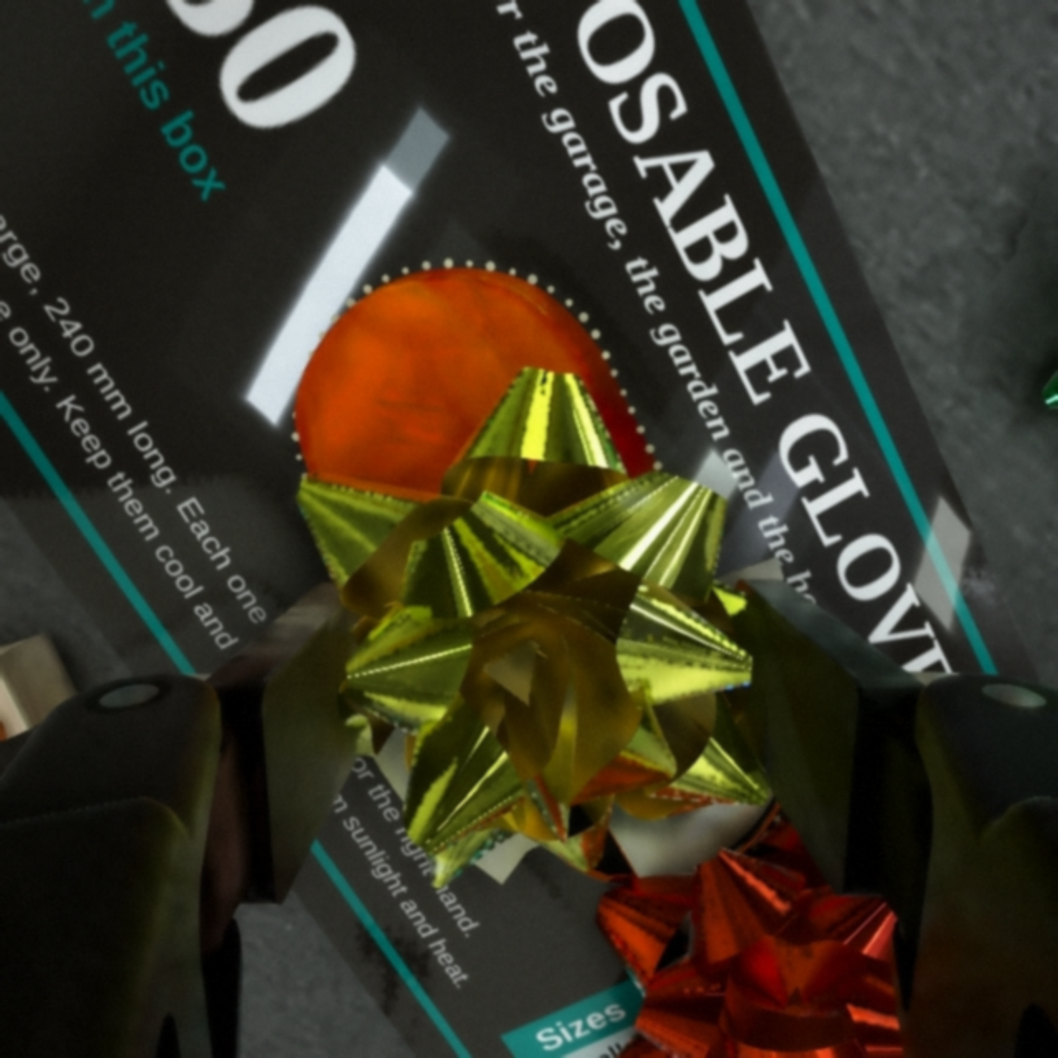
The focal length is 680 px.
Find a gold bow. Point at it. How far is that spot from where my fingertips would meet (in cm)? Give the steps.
Where the fingertips would meet: pixel (548, 646), depth ≈ 10.0 cm
Gold bow: pixel (597, 652), depth ≈ 8.5 cm
Ahead = object depth - fingertip depth = 8.5 - 10.0 = -1.5 cm
Right of the fingertips ≈ 0.6 cm
Down from the fingertips ≈ -0.2 cm
Straight-line distance = √(ahead² + right² + down²) = √((-1.5)² + 0.6² + (-0.2)²) = 1.6 cm
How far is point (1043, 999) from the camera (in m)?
0.03
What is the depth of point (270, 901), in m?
0.06
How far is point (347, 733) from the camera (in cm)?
8.6
